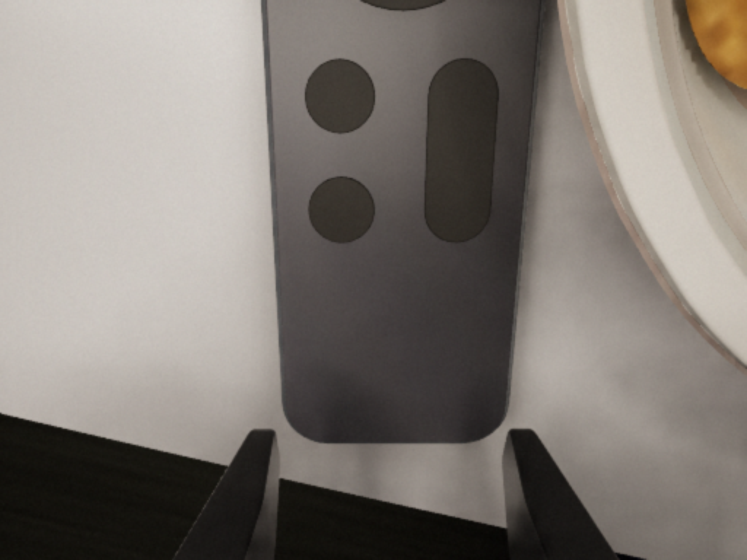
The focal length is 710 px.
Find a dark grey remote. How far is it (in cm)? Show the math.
Location: (417, 242)
Endpoints: (273, 221), (524, 221)
Span in pixels = 524 - 273 = 251 px
Real span ≈ 4.6 cm
Depth = focal length × real span / span in pixels = 710 × 4.6 / 251 = 13.0 cm
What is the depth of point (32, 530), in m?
1.138
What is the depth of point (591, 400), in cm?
15.4
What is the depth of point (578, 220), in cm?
13.8
